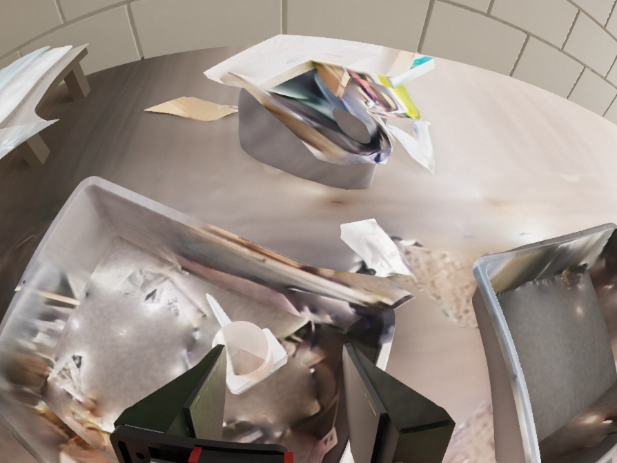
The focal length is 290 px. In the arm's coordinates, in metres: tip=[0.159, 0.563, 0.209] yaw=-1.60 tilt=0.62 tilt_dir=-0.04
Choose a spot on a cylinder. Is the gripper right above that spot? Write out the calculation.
Cylinder: at (258, 363)
Spot straight below the gripper: (285, 379)
Gap right in the picture: about -0.018 m
Gap up in the picture: about 0.004 m
Picture right, in the arm's axes = (cos(yaw), sin(yaw)) = (cos(-1.60), sin(-1.60)) = (-0.029, -1.000)
Picture up, in the arm's axes = (-sin(yaw), cos(yaw)) = (1.000, -0.029)
Move = gap right * picture right + gap up * picture up = -0.018 * (-0.029, -1.000) + 0.004 * (1.000, -0.029) = (0.005, 0.018) m
Target = tip + move = (0.159, 0.563) + (0.005, 0.018) = (0.164, 0.581) m
Length of the move = sqrt(0.005^2 + 0.018^2) = 0.019 m
Lined up (within 0.02 m)? 0.019 < 0.02, so yes
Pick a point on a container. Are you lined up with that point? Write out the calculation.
Container: at (338, 122)
Spot straight below the gripper: (285, 379)
Gap right in the picture: about 0.062 m
Gap up in the picture: about 0.273 m
Picture right, in the arm's axes = (cos(yaw), sin(yaw)) = (cos(-1.60), sin(-1.60)) = (-0.029, -1.000)
Picture up, in the arm's axes = (-sin(yaw), cos(yaw)) = (1.000, -0.029)
Move = gap right * picture right + gap up * picture up = 0.062 * (-0.029, -1.000) + 0.273 * (1.000, -0.029) = (0.271, -0.070) m
Target = tip + move = (0.159, 0.563) + (0.271, -0.070) = (0.430, 0.493) m
Length of the move = sqrt(0.271^2 + (-0.070)^2) = 0.280 m
Lined up (within 0.02 m)? 0.280 >= 0.02, so no
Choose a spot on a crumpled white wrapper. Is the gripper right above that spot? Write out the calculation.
Crumpled white wrapper: at (380, 244)
Spot straight below the gripper: (285, 379)
Gap right in the picture: about 0.110 m
Gap up in the picture: about 0.147 m
Picture right, in the arm's axes = (cos(yaw), sin(yaw)) = (cos(-1.60), sin(-1.60)) = (-0.029, -1.000)
Picture up, in the arm's axes = (-sin(yaw), cos(yaw)) = (1.000, -0.029)
Move = gap right * picture right + gap up * picture up = 0.110 * (-0.029, -1.000) + 0.147 * (1.000, -0.029) = (0.144, -0.114) m
Target = tip + move = (0.159, 0.563) + (0.144, -0.114) = (0.303, 0.449) m
Length of the move = sqrt(0.144^2 + (-0.114)^2) = 0.184 m
Lined up (within 0.02 m)? 0.184 >= 0.02, so no
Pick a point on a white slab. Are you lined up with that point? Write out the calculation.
White slab: at (264, 67)
Spot straight below the gripper: (285, 379)
Gap right in the picture: about -0.026 m
Gap up in the picture: about 0.296 m
Picture right, in the arm's axes = (cos(yaw), sin(yaw)) = (cos(-1.60), sin(-1.60)) = (-0.029, -1.000)
Picture up, in the arm's axes = (-sin(yaw), cos(yaw)) = (1.000, -0.029)
Move = gap right * picture right + gap up * picture up = -0.026 * (-0.029, -1.000) + 0.296 * (1.000, -0.029) = (0.297, 0.017) m
Target = tip + move = (0.159, 0.563) + (0.297, 0.017) = (0.456, 0.580) m
Length of the move = sqrt(0.297^2 + 0.017^2) = 0.297 m
Lined up (within 0.02 m)? 0.297 >= 0.02, so no
